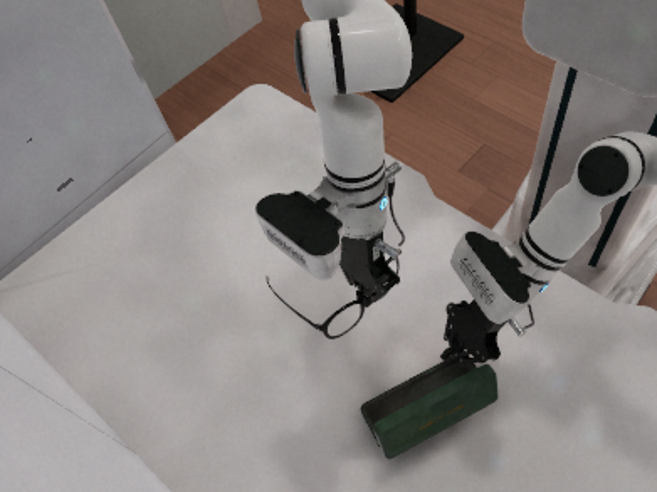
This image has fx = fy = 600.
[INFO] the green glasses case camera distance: 698 millimeters
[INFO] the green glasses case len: 162 millimeters
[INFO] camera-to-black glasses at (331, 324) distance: 729 millimeters
